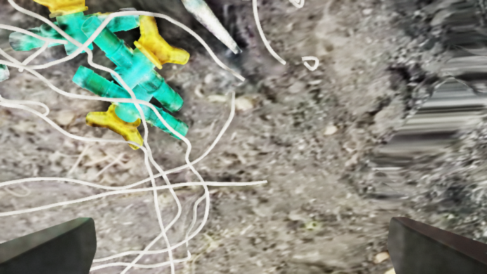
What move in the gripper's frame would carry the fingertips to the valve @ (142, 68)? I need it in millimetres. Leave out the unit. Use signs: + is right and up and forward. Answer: -76, -22, 257
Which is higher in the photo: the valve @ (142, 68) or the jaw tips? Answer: The valve @ (142, 68)
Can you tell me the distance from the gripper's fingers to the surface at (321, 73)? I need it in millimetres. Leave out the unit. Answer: 274
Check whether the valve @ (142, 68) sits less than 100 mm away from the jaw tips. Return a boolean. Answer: False
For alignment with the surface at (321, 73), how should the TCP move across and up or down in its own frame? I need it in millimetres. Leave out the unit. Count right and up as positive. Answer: 61, -27
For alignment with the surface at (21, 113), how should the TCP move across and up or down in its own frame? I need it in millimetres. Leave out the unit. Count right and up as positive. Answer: -189, -70
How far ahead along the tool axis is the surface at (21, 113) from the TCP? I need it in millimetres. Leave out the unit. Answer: 292
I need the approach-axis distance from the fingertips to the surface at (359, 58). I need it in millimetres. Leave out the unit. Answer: 255
